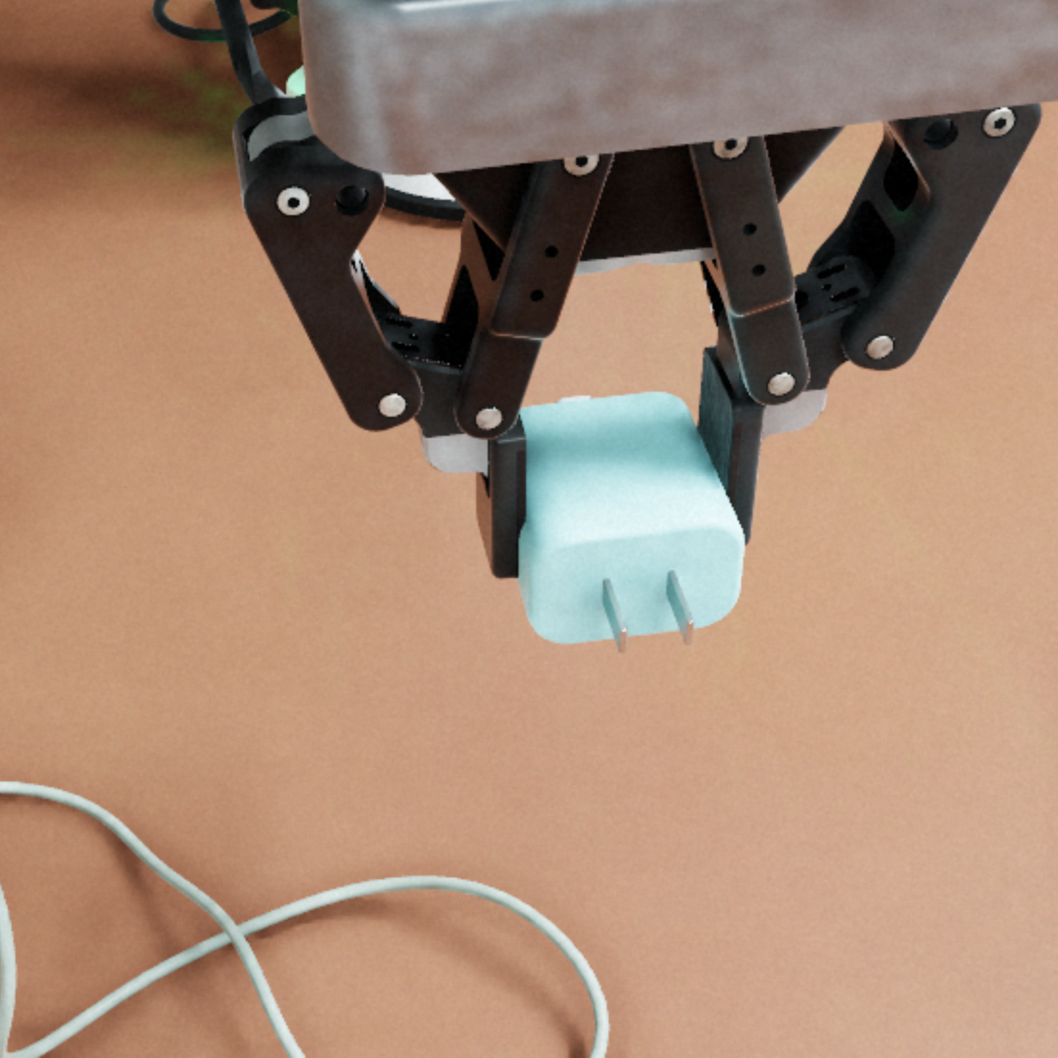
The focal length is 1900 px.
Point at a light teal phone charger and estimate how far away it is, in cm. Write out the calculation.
Location: (600, 496)
Endpoints: (630, 393), (630, 635)
Apparent size = 635 − 393 = 242 px
Real size ≈ 5.1 cm
Distance from the camera = focal length × real size / apparent size = 1900 × 5.1 / 242 = 40.0 cm
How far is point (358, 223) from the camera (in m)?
0.322
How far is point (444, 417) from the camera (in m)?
0.357
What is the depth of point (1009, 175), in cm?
33.2
